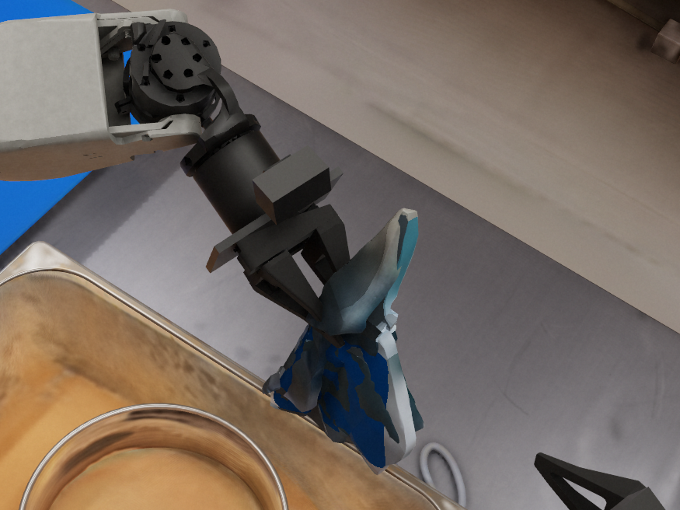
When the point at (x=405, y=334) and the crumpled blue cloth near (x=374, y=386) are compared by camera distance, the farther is the point at (x=405, y=334).
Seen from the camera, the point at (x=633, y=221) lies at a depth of 2.54 metres.
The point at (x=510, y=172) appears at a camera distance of 2.59 metres.
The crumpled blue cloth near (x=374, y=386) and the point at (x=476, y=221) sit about 0.65 metres from each other.
